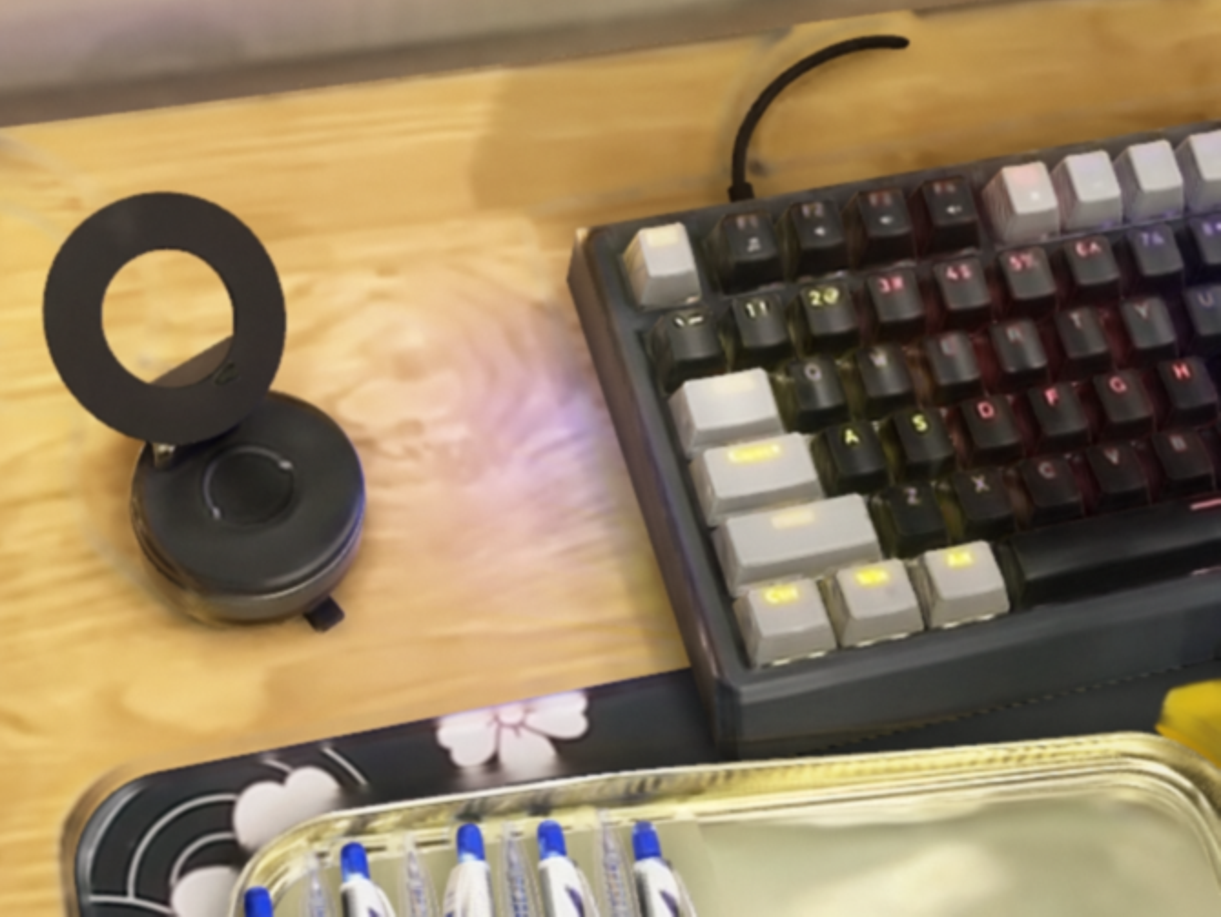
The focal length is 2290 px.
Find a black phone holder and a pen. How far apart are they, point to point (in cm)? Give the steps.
Black phone holder: pixel (243, 500), depth ≈ 58.0 cm
Pen: pixel (656, 896), depth ≈ 54.9 cm
Gap in the image plane ≈ 13.9 cm
Depth gap = 58.0 - 54.9 = 3.1 cm
Distance = sqrt(gap in the image plane^2 + depth gap^2) = sqrt(13.9^2 + 3.1^2) = 14.2 cm
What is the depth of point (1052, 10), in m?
0.718
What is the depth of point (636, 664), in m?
0.595
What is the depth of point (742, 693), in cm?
57.3
